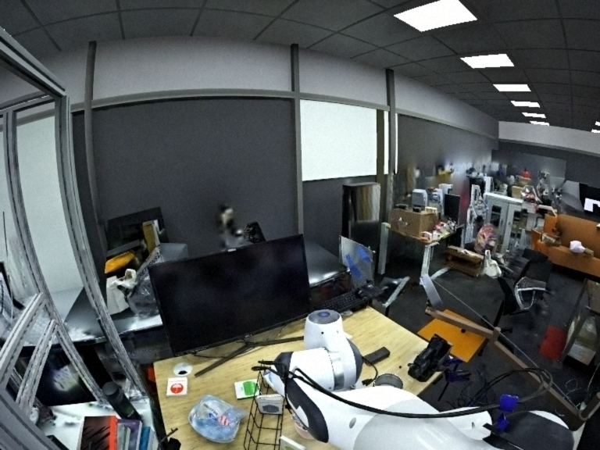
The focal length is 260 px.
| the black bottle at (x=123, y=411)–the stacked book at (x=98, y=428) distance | 14.1 centimeters. |
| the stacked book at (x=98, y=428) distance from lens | 48.4 centimeters. |
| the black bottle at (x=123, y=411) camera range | 62.2 centimeters. |
